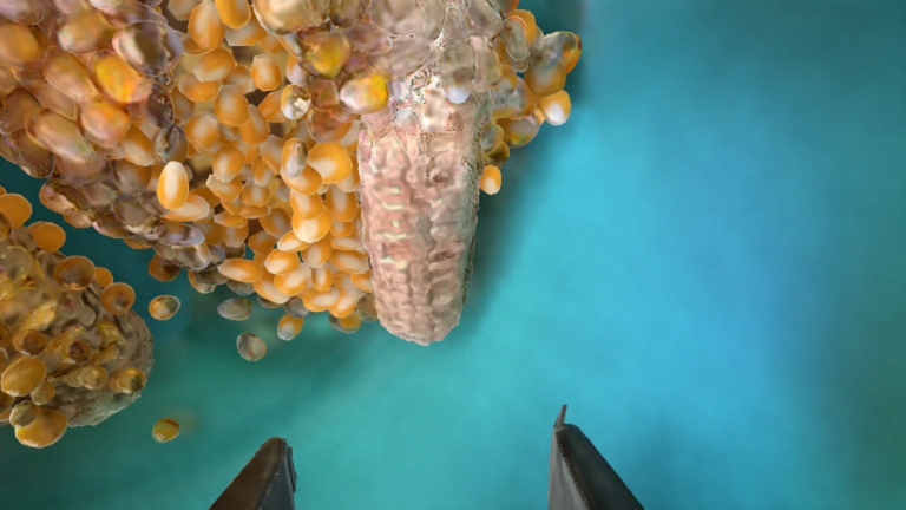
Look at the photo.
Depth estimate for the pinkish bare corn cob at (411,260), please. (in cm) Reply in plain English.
From the lens, the pinkish bare corn cob at (411,260) is about 14.9 cm away.
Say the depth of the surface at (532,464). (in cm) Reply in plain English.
The surface at (532,464) appears at a camera distance of 15.0 cm.
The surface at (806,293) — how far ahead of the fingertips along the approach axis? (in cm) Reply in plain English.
In the gripper's forward direction, the gap from the tips to the surface at (806,293) measures 1.9 cm.
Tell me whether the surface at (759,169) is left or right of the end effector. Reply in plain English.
To center on the surface at (759,169), the arm must translate right.
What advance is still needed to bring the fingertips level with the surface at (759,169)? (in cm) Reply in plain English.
Ignoring sideways offset, the surface at (759,169) is ahead of the fingertips along the tool axis by 3.9 cm.
